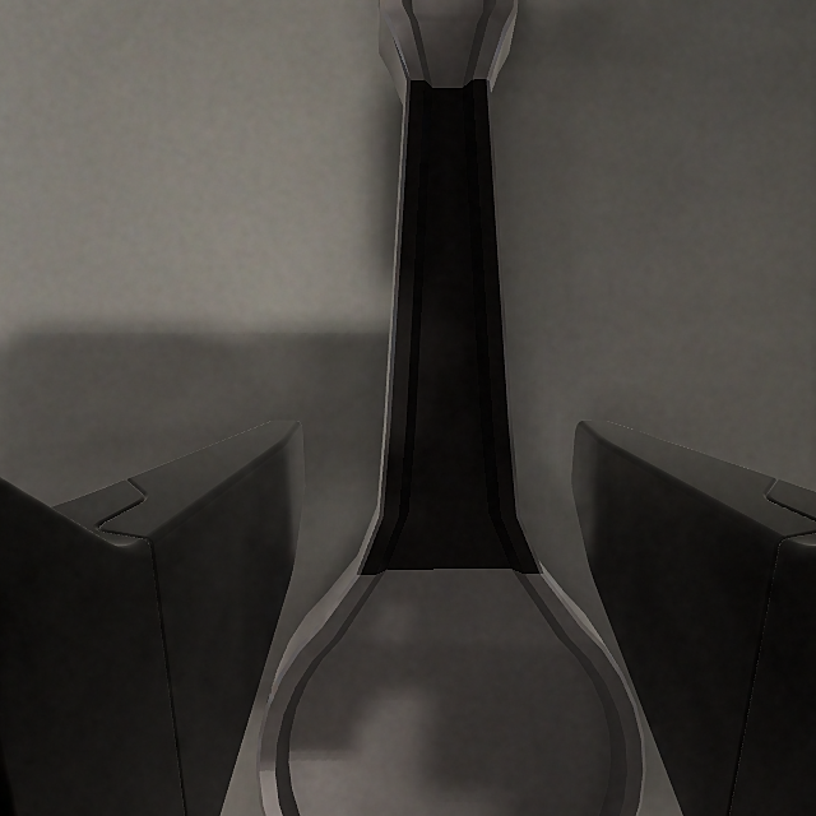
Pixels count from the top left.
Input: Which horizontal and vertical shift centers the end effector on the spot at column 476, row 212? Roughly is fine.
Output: 1cm right, 3cm up
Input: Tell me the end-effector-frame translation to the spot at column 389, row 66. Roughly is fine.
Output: 1cm left, 5cm up, 3cm forward
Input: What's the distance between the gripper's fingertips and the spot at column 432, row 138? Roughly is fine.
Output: 5cm
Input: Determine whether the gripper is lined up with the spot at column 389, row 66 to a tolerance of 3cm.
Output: Nope
